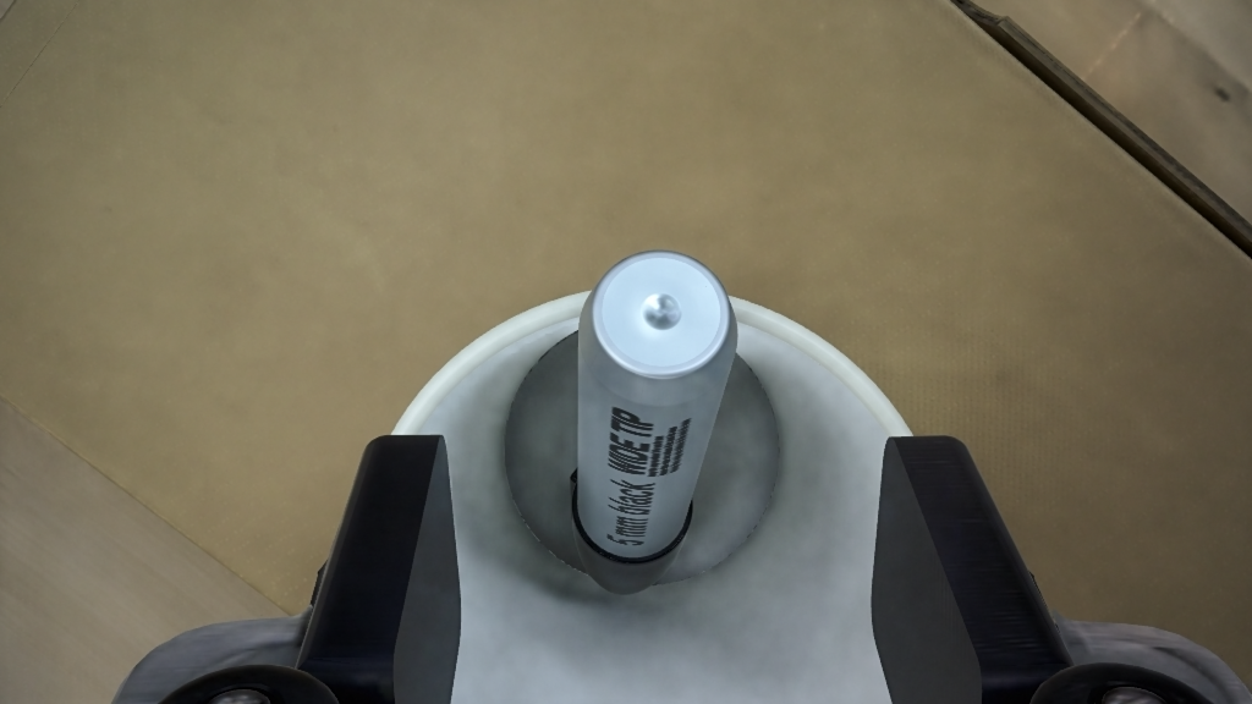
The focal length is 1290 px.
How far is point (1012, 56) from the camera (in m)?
0.292
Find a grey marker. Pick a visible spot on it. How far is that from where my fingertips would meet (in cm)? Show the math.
Where the fingertips would meet: at (664, 519), depth ≈ 12.4 cm
Grey marker: at (631, 315), depth ≈ 16.1 cm
Ahead = object depth - fingertip depth = 16.1 - 12.4 = 3.7 cm
Right of the fingertips ≈ -0.3 cm
Down from the fingertips ≈ -2.1 cm
Distance = sqrt(ahead^2 + right^2 + down^2) = sqrt(3.7^2 + (-0.3)^2 + (-2.1)^2) = 4.3 cm
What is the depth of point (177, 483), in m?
0.300
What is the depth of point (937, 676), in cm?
9.8
